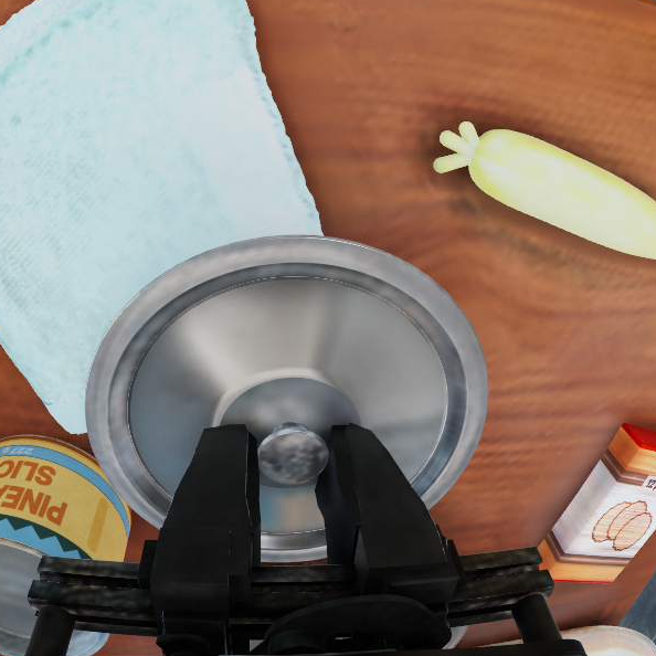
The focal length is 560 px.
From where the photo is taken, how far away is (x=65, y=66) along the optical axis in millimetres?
122

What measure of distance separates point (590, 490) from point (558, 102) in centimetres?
15.2

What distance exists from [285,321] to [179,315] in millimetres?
23

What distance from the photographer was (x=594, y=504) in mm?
205

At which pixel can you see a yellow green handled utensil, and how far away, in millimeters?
(507, 166), 136 millimeters

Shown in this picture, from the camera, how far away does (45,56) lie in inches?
4.72

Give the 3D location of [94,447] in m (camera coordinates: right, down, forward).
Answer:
(-0.058, 0.030, 0.129)

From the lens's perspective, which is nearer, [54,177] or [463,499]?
[54,177]

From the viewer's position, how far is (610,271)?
0.174 m

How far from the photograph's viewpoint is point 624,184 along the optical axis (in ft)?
0.474

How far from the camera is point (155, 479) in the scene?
14.0 centimetres

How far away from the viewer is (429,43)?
0.138 m

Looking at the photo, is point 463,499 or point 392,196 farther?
point 463,499

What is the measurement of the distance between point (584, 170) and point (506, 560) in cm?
10.2

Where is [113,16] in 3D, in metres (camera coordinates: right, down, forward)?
(-0.052, -0.080, 0.119)

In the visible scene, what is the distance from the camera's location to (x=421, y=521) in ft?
0.324

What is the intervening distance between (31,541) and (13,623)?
0.053 meters

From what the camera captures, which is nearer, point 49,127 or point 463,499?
point 49,127
